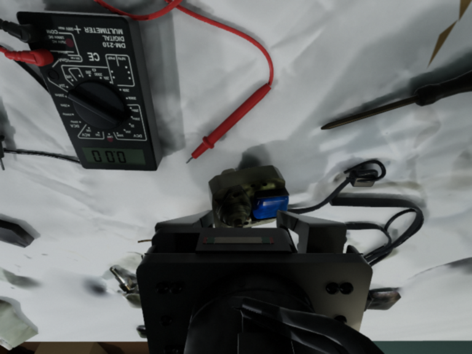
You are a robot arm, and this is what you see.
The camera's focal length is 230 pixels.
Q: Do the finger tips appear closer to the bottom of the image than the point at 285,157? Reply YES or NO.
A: YES.
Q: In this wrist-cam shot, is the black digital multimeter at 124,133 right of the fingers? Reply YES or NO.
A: NO.
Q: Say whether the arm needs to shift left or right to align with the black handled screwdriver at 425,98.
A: Right.
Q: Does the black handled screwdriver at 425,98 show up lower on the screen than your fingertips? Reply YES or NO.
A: NO.
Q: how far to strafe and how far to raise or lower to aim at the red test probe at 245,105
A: Right 0.0 inches, up 3.7 inches.
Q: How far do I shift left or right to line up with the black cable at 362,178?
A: Right 4.8 inches.
